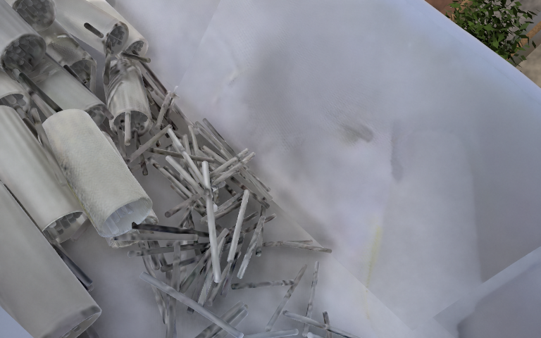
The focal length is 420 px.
Query: At what distance from the camera does the white cylinder seen at (x=109, y=184) appear? Roughly is fine. Spell it out.
Result: Fourteen centimetres.
Query: i need the depth for the spot at (x=472, y=158)
Roughly is fine. Spell it out.
Result: Nineteen centimetres.
Query: What's the range from the camera to the spot at (x=473, y=135)? Roughly is fine. Spell it out.
Result: Nineteen centimetres.
